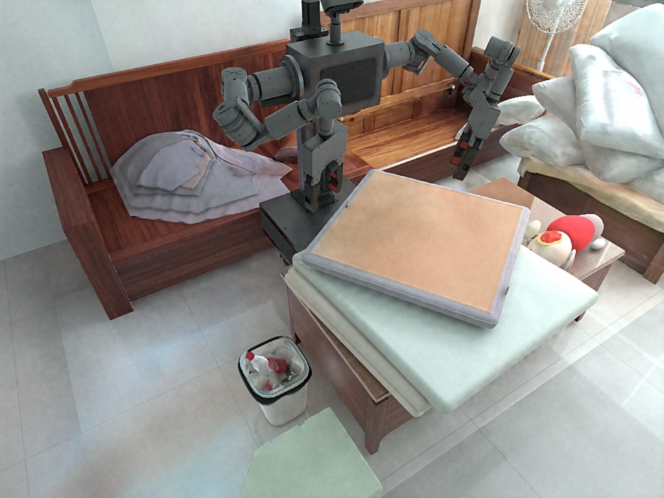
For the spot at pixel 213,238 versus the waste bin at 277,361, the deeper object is the spot at pixel 213,238.
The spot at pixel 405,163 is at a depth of 2.81 meters.
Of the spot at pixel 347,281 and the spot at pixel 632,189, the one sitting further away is the spot at pixel 632,189.
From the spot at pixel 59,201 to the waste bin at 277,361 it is 1.24 meters.
